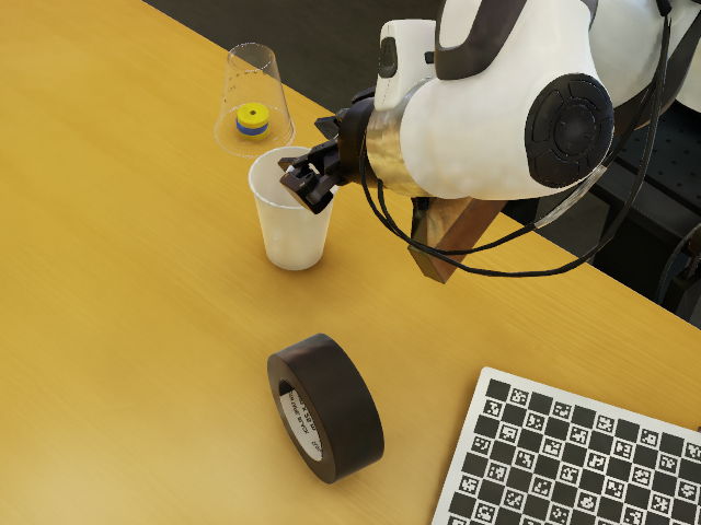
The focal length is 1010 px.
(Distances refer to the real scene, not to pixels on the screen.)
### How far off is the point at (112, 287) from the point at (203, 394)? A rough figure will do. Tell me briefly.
Somewhere around 6 inches.

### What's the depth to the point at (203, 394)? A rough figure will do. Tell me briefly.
That's 37 inches.

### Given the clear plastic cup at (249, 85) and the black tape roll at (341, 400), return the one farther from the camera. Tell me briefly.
The farther one is the clear plastic cup.

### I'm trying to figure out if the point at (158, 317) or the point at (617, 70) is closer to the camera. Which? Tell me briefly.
The point at (617, 70) is closer.

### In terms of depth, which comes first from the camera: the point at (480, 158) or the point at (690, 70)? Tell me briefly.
The closer one is the point at (480, 158).

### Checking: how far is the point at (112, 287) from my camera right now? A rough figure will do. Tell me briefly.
That's 41 inches.

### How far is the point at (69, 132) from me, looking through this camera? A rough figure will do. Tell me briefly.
Roughly 46 inches.

